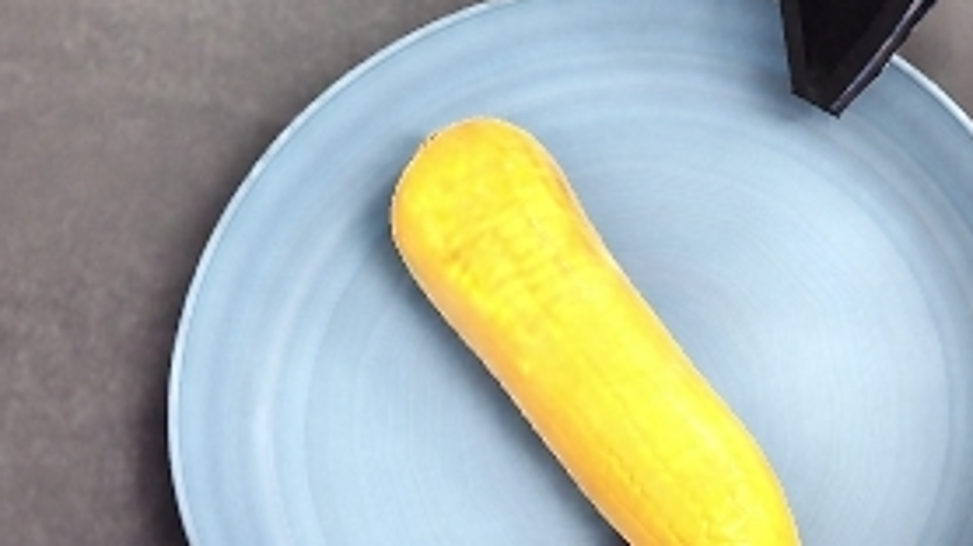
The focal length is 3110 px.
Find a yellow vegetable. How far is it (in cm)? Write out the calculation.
Pixel: (589, 383)
Endpoints: (518, 409), (654, 312)
Apparent span = sqrt((654 - 518)^2 + (409 - 312)^2) = 167 px
Physical span: about 3.7 cm
Depth = focal length * physical span / apparent span = 3110 * 3.7 / 167 = 68.9 cm
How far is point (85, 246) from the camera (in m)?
0.738
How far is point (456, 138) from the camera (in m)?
0.692
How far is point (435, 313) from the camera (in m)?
0.713
